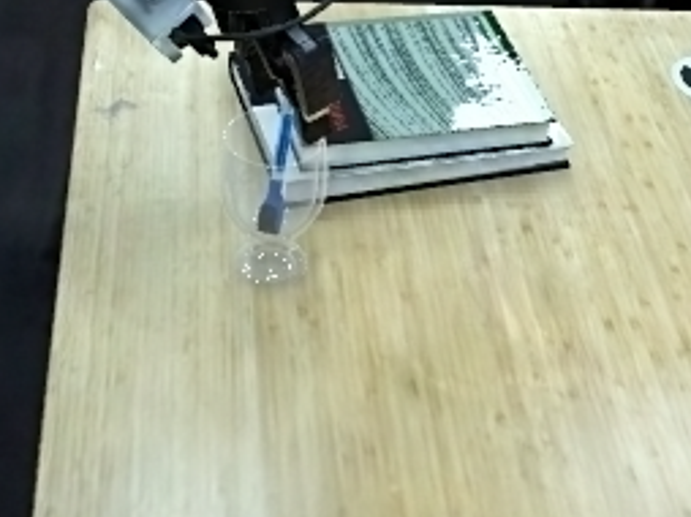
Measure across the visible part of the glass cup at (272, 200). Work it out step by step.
Physical span ≈ 15.1 cm
Edge pixels: (272, 106), (272, 287)
Span in pixels = 287 - 106 = 181 px
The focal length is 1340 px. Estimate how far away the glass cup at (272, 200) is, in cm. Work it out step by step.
Depth = focal length × physical span / span in pixels = 1340 × 15.1 / 181 = 111.8 cm
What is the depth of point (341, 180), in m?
1.203
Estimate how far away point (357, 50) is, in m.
1.295
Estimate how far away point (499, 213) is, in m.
1.226
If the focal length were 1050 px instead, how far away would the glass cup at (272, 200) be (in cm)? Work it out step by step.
Depth = focal length × physical span / span in pixels = 1050 × 15.1 / 181 = 87.6 cm
